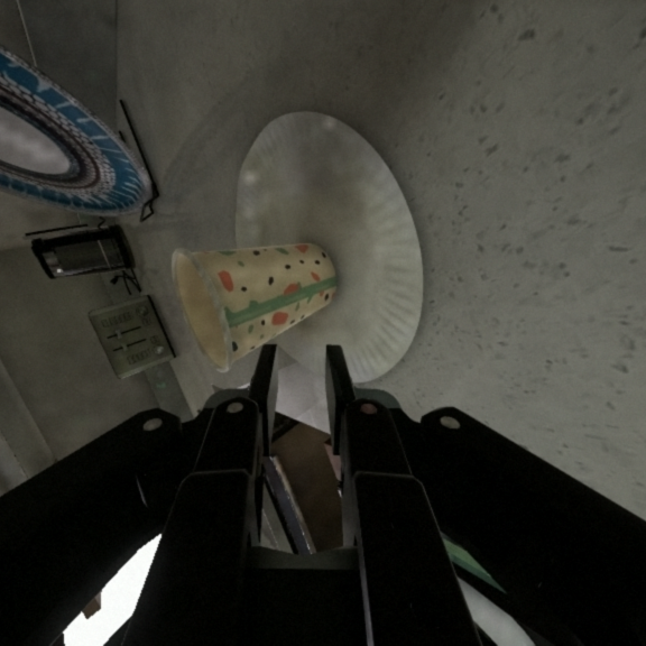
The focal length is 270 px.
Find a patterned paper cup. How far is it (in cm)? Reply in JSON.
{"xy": [249, 301], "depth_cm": 17.2}
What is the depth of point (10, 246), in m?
0.981
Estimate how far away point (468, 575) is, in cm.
34.1
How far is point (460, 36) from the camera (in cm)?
12.0
